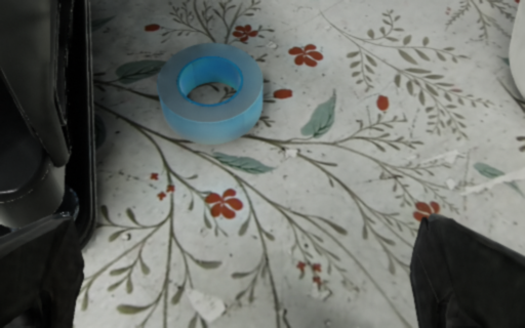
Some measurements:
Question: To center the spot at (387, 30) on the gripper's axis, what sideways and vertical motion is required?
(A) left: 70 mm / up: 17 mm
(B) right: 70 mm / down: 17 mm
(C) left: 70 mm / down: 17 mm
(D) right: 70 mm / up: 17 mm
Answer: B

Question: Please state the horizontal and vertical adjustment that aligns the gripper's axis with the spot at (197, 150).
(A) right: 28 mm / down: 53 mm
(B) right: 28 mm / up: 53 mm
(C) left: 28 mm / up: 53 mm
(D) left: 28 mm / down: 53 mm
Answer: D

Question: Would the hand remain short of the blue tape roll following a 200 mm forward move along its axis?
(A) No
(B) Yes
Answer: A

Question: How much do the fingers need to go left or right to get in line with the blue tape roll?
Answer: left: 18 mm

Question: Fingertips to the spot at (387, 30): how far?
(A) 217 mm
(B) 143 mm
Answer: A

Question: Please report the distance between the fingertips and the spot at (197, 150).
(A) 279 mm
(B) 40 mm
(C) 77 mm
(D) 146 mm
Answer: D

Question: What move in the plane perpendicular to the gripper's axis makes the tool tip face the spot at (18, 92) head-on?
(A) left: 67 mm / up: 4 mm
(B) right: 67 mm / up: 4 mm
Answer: A

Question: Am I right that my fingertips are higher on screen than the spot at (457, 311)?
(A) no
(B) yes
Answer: B

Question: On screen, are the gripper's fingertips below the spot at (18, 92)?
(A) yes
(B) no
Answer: A

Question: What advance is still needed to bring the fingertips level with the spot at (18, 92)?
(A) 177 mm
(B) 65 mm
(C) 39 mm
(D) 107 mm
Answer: B

